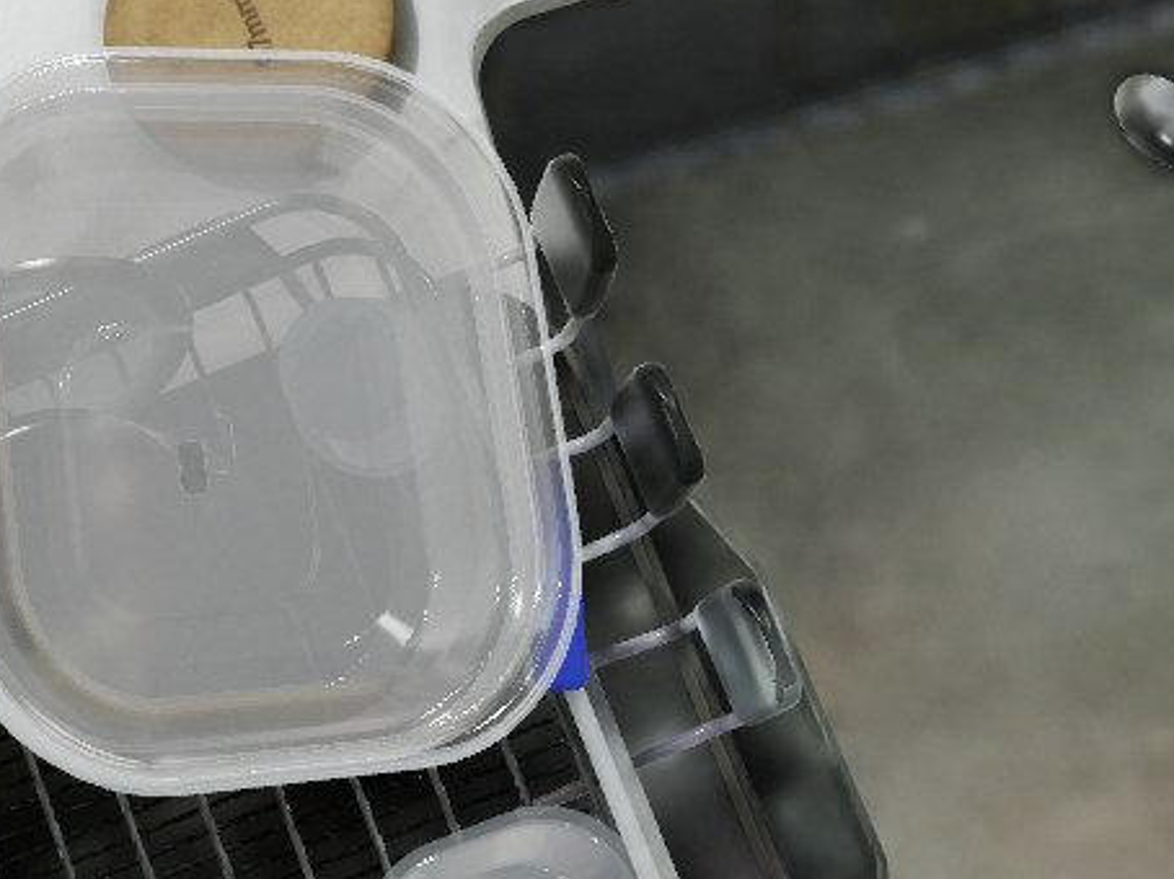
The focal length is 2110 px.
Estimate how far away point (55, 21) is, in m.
0.72
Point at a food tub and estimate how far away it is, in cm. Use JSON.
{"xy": [151, 252], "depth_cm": 48.9}
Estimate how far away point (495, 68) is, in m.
0.77
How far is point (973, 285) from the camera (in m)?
0.91
